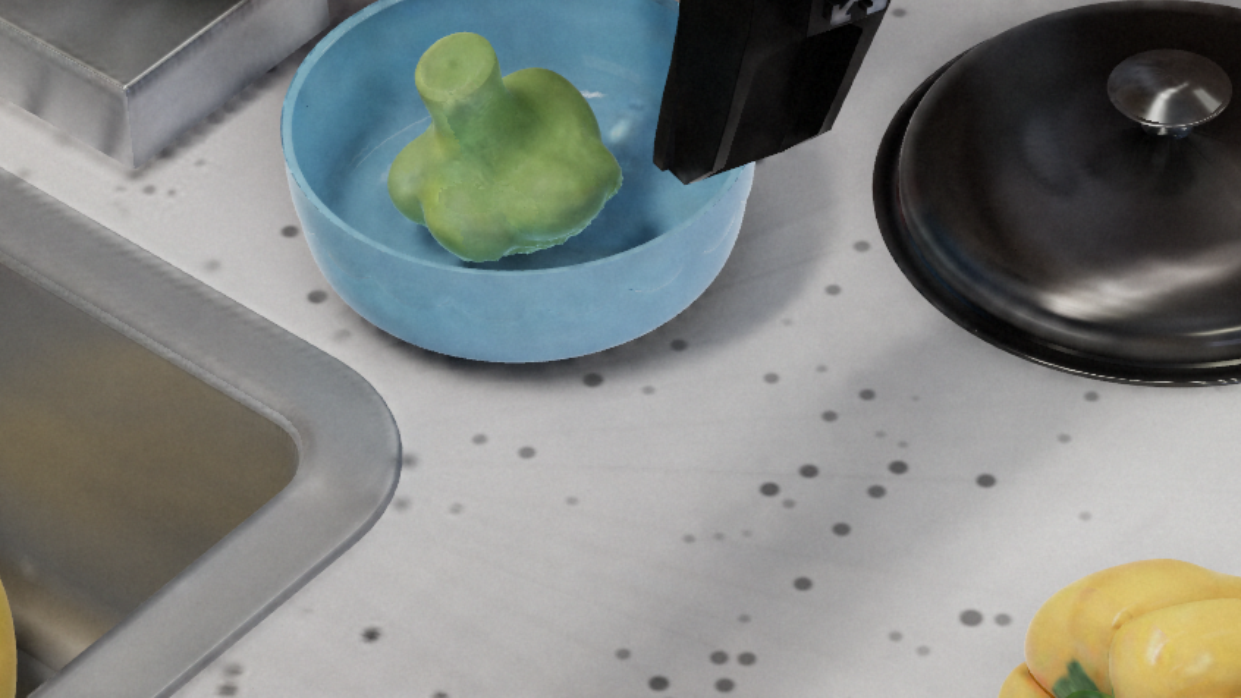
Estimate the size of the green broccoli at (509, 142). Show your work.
Actual span ~ 3.3 cm
Opposite edges: (455, 254), (546, 69)
Span in pixels = sqrt((546 - 455)**2 + (254 - 69)**2) = 206 px
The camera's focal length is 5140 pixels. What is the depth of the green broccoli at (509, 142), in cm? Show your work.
Distance from the camera = focal length * actual span / span in pixels = 5140 * 3.3 / 206 = 82.3 cm
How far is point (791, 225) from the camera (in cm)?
83.8
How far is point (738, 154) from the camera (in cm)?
76.2
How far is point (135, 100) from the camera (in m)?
0.84
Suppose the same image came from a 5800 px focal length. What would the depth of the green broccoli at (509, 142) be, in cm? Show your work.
Distance from the camera = focal length * actual span / span in pixels = 5800 * 3.3 / 206 = 92.9 cm
